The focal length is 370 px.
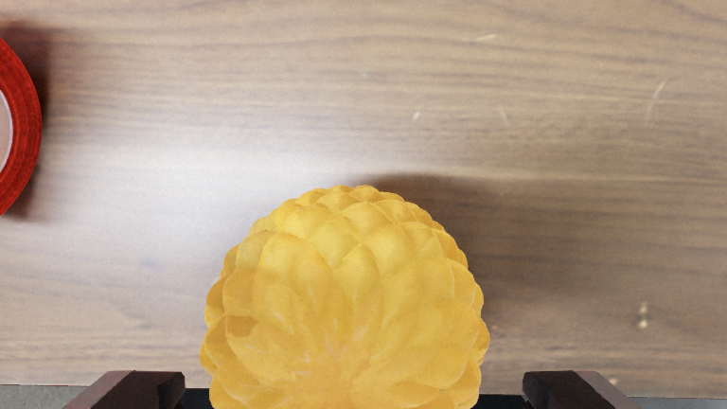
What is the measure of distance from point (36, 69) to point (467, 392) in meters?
0.219

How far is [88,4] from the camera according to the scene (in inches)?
6.57

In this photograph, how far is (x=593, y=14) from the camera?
0.169 m

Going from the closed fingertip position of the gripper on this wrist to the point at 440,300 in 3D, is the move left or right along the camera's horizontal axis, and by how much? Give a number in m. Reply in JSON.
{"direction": "right", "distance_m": 0.020}

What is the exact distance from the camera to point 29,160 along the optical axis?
0.552 feet

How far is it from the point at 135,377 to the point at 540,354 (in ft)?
0.580

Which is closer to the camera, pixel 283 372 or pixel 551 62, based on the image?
pixel 283 372

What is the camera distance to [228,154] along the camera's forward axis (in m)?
0.174

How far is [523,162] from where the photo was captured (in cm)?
17.5

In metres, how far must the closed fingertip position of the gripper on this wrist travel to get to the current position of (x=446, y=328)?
0.026

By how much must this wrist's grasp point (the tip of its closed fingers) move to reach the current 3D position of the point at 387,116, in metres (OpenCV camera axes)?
(0.013, -0.084, 0.088)

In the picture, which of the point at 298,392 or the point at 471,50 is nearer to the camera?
the point at 298,392

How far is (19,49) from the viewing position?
16.8cm

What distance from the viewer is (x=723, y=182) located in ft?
0.581

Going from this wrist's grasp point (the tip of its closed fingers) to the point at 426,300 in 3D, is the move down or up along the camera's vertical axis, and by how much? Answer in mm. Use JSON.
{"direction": "up", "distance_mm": 21}

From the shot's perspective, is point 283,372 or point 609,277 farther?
point 609,277

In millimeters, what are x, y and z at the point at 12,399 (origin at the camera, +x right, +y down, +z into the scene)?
(-1030, 572, 1095)

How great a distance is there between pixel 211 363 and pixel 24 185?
143 mm

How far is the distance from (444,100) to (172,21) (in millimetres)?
128

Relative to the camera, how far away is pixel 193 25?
0.168 meters

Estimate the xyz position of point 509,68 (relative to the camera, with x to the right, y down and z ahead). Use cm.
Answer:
(6.7, -6.2, 17.1)

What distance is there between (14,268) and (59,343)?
0.136 feet

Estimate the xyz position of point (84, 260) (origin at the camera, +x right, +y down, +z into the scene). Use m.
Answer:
(-0.133, 0.027, 0.178)

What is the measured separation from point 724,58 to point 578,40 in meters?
0.068

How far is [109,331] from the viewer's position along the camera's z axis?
0.596 ft
